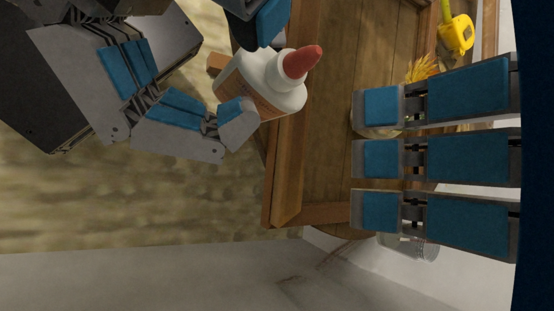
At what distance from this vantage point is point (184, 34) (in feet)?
2.26

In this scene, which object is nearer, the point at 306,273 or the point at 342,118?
the point at 342,118

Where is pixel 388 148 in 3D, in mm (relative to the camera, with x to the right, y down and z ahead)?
(65, -4, 137)

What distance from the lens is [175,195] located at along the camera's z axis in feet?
3.35

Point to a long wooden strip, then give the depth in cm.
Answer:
(492, 43), 61.7 cm

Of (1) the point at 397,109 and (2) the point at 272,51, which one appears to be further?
(2) the point at 272,51

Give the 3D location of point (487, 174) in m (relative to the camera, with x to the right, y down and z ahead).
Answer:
(0.094, 0.009, 0.104)

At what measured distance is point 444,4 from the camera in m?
0.57

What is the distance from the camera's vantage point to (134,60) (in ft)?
0.49

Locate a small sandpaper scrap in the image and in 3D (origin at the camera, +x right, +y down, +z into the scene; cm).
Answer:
(446,63), at (44.6, -24.0, 62.5)

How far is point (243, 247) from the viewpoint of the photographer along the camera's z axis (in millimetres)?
1102

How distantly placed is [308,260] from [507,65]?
1.07 meters

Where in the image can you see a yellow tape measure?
(459, 41)

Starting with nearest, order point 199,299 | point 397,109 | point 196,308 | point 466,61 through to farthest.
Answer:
point 397,109 < point 196,308 < point 199,299 < point 466,61

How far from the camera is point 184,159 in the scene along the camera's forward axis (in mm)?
1040

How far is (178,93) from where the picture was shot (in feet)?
0.67

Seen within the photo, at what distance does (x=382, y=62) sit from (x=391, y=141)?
456mm

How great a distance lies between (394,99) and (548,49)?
134 millimetres

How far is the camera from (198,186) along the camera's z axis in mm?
1070

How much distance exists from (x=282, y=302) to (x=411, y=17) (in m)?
0.81
